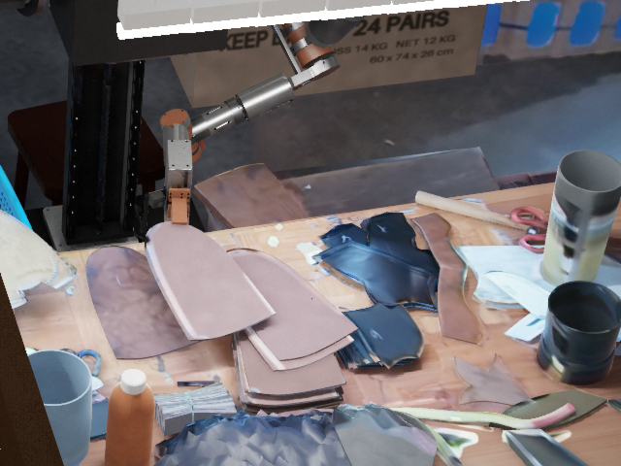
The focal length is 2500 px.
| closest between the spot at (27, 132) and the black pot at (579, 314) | the black pot at (579, 314) |
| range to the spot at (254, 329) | 4.36 m |
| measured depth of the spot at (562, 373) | 4.40 m |
